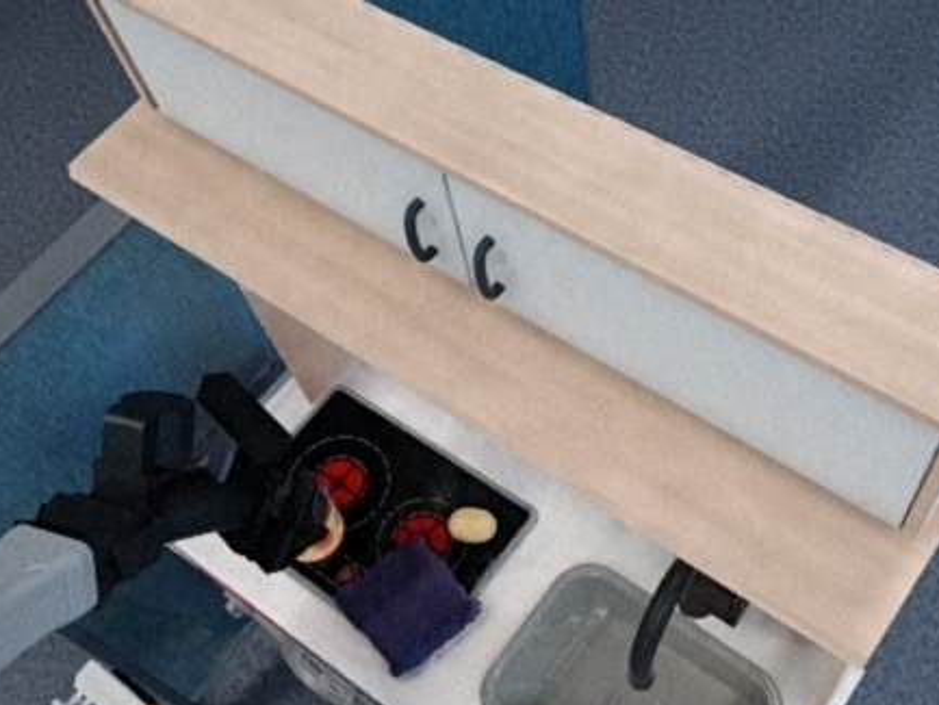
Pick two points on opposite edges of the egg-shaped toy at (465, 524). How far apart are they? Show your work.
Physical size: about 4.5 cm
Edges: (449, 524), (496, 524)
Size in pixels = 496 - 449 = 47 px
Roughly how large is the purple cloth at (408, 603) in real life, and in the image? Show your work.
Physical size: about 9.9 cm
Edges: (367, 637), (450, 570)
Size in pixels = sqrt((450 - 367)^2 + (637 - 570)^2) = 107 px
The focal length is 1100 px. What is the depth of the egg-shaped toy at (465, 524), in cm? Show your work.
Distance = focal length * physical size / size in pixels = 1100 * 4.5 / 47 = 105.3 cm
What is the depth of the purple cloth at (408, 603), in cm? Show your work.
Distance = focal length * physical size / size in pixels = 1100 * 9.9 / 107 = 101.8 cm
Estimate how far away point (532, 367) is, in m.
0.662
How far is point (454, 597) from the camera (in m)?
1.034
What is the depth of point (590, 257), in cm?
56.5
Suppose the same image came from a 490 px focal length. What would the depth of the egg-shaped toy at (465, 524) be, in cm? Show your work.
Distance = focal length * physical size / size in pixels = 490 * 4.5 / 47 = 46.9 cm
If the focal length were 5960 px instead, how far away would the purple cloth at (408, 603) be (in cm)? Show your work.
Distance = focal length * physical size / size in pixels = 5960 * 9.9 / 107 = 551.4 cm
